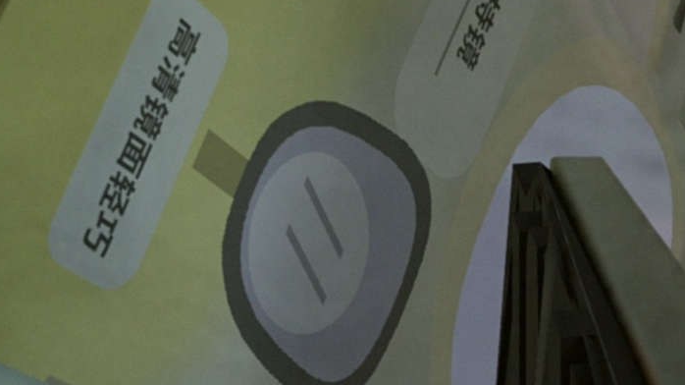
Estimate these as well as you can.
<question>Which is at a greater distance from the camera, the surface at [650, 44] or the surface at [17, 315]?</question>
<answer>the surface at [650, 44]</answer>
<question>quick check: the surface at [489, 58] or the surface at [33, 178] closer to cam?</question>
<answer>the surface at [33, 178]</answer>
<question>Looking at this photo, what's the depth of the surface at [132, 275]? (in mm)</question>
<answer>154 millimetres</answer>
